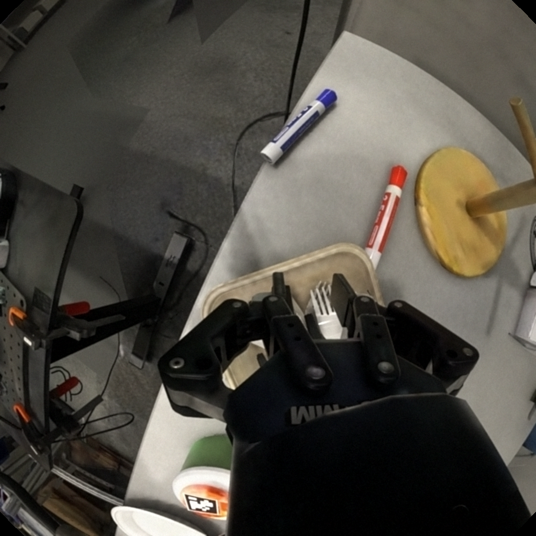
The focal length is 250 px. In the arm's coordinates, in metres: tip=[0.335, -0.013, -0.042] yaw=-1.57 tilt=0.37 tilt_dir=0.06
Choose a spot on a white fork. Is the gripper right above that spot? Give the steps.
White fork: at (331, 322)
Going straight down, the gripper lands at: (298, 279)
Gap right in the picture ~ 0.034 m
Gap up in the picture ~ -0.041 m
Picture right, in the arm's axes = (cos(yaw), sin(yaw)) = (cos(-1.57), sin(-1.57)) = (0.001, -1.000)
Picture up, in the arm's axes = (-sin(yaw), cos(yaw)) = (1.000, 0.001)
Move = gap right * picture right + gap up * picture up = 0.034 * (0.001, -1.000) + (-0.041) * (1.000, 0.001) = (-0.041, -0.034) m
New position = tip + move = (0.335, -0.013) + (-0.041, -0.034) = (0.294, -0.047) m
Distance to move = sqrt((-0.041)**2 + (-0.034)**2) = 0.053 m
Lined up (within 0.02 m)? 0.053 >= 0.02, so no
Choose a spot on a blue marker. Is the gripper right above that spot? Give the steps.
Blue marker: at (294, 132)
Going straight down, the gripper lands at: (298, 279)
Gap right in the picture ~ -0.006 m
Gap up in the picture ~ 0.149 m
Picture right, in the arm's axes = (cos(yaw), sin(yaw)) = (cos(-1.57), sin(-1.57)) = (0.001, -1.000)
Picture up, in the arm's axes = (-sin(yaw), cos(yaw)) = (1.000, 0.001)
Move = gap right * picture right + gap up * picture up = -0.006 * (0.001, -1.000) + 0.149 * (1.000, 0.001) = (0.149, 0.006) m
New position = tip + move = (0.335, -0.013) + (0.149, 0.006) = (0.484, -0.007) m
Distance to move = sqrt(0.149**2 + 0.006**2) = 0.149 m
Lined up (within 0.02 m)? 0.149 >= 0.02, so no
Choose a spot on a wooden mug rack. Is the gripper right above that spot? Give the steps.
Wooden mug rack: at (453, 214)
Going straight down, the gripper lands at: (298, 279)
Gap right in the picture ~ 0.184 m
Gap up in the picture ~ 0.078 m
Picture right, in the arm's axes = (cos(yaw), sin(yaw)) = (cos(-1.57), sin(-1.57)) = (0.001, -1.000)
Picture up, in the arm's axes = (-sin(yaw), cos(yaw)) = (1.000, 0.001)
Move = gap right * picture right + gap up * picture up = 0.184 * (0.001, -1.000) + 0.078 * (1.000, 0.001) = (0.078, -0.184) m
New position = tip + move = (0.335, -0.013) + (0.078, -0.184) = (0.413, -0.197) m
Distance to move = sqrt(0.078**2 + (-0.184)**2) = 0.200 m
Lined up (within 0.02 m)? 0.200 >= 0.02, so no
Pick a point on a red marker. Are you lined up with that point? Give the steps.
Red marker: at (386, 204)
Going straight down, the gripper lands at: (298, 279)
Gap right in the picture ~ 0.090 m
Gap up in the picture ~ 0.077 m
Picture right, in the arm's axes = (cos(yaw), sin(yaw)) = (cos(-1.57), sin(-1.57)) = (0.001, -1.000)
Picture up, in the arm's axes = (-sin(yaw), cos(yaw)) = (1.000, 0.001)
Move = gap right * picture right + gap up * picture up = 0.090 * (0.001, -1.000) + 0.077 * (1.000, 0.001) = (0.077, -0.090) m
New position = tip + move = (0.335, -0.013) + (0.077, -0.090) = (0.412, -0.103) m
Distance to move = sqrt(0.077**2 + (-0.090)**2) = 0.118 m
Lined up (within 0.02 m)? 0.118 >= 0.02, so no
